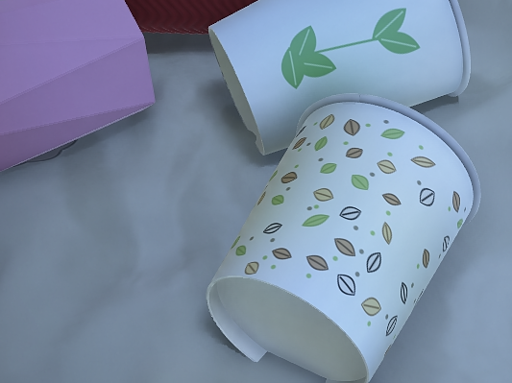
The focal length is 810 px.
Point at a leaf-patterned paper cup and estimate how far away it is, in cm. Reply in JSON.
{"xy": [343, 239], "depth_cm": 22.1}
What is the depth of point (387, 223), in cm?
22.7
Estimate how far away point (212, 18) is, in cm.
34.6
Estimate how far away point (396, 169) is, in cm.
23.4
